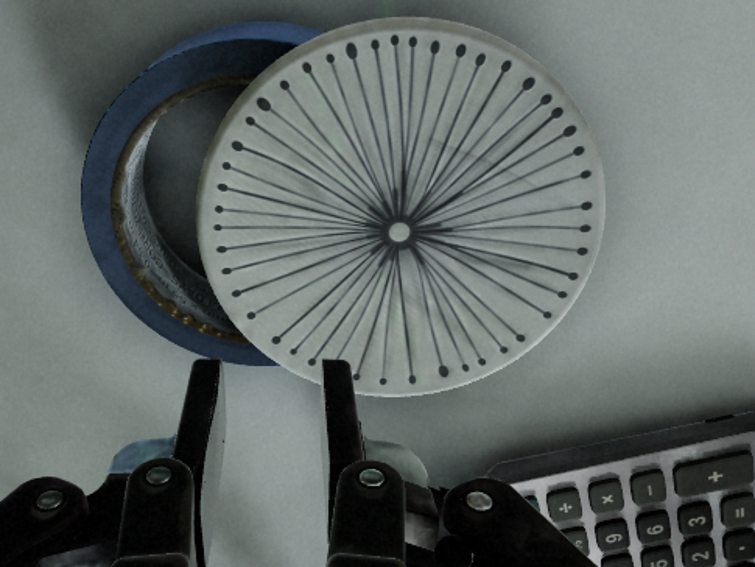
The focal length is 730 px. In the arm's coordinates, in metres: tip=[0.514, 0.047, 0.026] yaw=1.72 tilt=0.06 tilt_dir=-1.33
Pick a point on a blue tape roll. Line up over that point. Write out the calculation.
Blue tape roll: pixel (111, 154)
Spot straight below the gripper: (282, 327)
Gap right in the picture ~ -0.045 m
Gap up in the picture ~ 0.046 m
Picture right, in the arm's axes = (cos(yaw), sin(yaw)) = (cos(1.72), sin(1.72)) = (-0.149, 0.989)
Picture up, in the arm's axes = (-sin(yaw), cos(yaw)) = (-0.989, -0.149)
Move = gap right * picture right + gap up * picture up = -0.045 * (-0.149, 0.989) + 0.046 * (-0.989, -0.149) = (-0.039, -0.051) m
New position = tip + move = (0.514, 0.047) + (-0.039, -0.051) = (0.475, -0.004) m
Distance to move = sqrt((-0.039)**2 + (-0.051)**2) = 0.064 m
Already lined up (within 0.02 m)? 0.064 >= 0.02, so no
